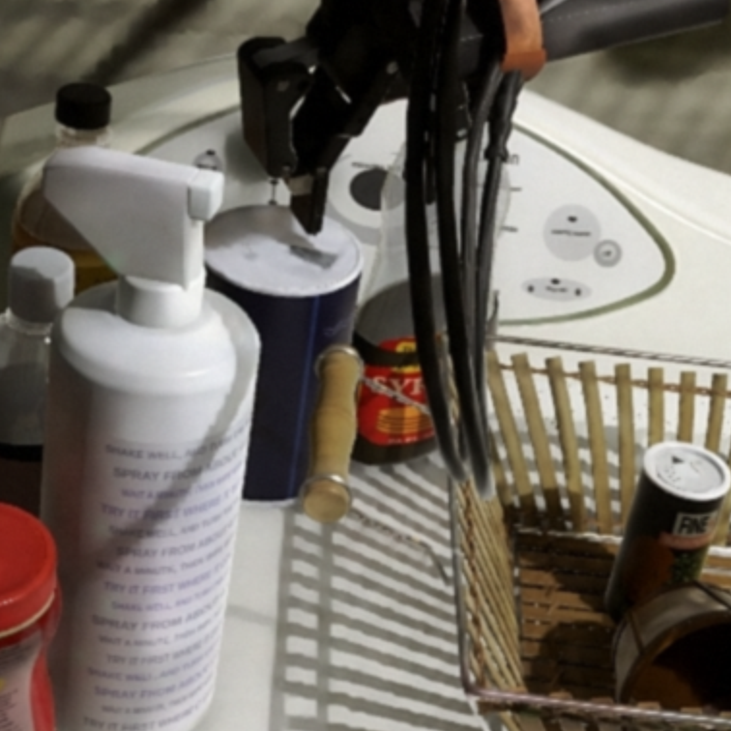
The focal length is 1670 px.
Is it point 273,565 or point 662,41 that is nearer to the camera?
point 273,565

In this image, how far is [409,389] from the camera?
893mm

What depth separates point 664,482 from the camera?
2.592 ft

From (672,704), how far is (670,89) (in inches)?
25.02

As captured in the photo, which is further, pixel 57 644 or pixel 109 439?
pixel 57 644

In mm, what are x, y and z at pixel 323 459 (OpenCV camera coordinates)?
(-18, 39, 711)

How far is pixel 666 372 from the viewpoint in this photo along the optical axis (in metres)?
1.023

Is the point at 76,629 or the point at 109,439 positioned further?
the point at 76,629

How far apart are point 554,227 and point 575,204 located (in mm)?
19

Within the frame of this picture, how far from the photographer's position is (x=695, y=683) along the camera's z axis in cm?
79.5

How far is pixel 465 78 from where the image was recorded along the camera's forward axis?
58.0cm

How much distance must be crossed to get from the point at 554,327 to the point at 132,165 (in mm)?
452

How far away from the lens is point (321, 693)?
78.3cm

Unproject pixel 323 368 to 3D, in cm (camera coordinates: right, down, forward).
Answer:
(-1.9, 0.1, 77.0)

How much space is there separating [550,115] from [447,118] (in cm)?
63.4

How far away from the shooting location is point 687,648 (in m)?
0.788

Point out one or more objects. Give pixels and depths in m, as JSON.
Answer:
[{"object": "small container", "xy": [681, 507], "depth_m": 0.789}, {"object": "white spray bottle", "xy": [175, 445], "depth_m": 0.637}]

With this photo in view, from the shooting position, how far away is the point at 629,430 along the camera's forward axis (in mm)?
883
